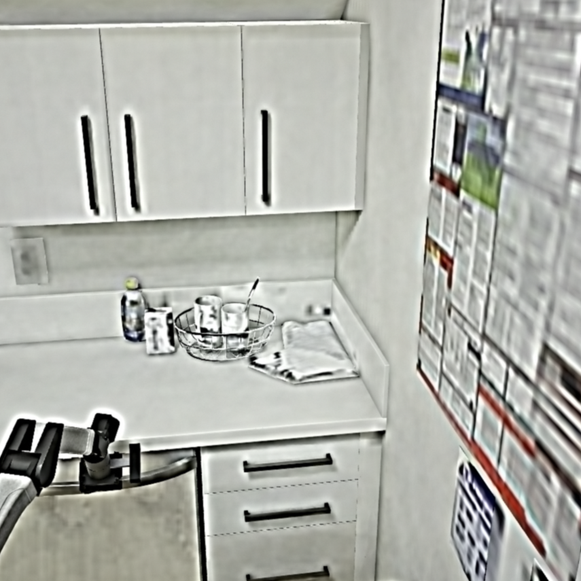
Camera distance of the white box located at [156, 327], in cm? 225
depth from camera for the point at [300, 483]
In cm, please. 202
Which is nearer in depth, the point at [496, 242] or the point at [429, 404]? point at [496, 242]
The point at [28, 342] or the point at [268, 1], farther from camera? point at [28, 342]
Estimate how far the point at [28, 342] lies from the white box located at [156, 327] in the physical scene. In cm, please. 46
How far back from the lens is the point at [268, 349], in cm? 232
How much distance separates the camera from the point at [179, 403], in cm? 201
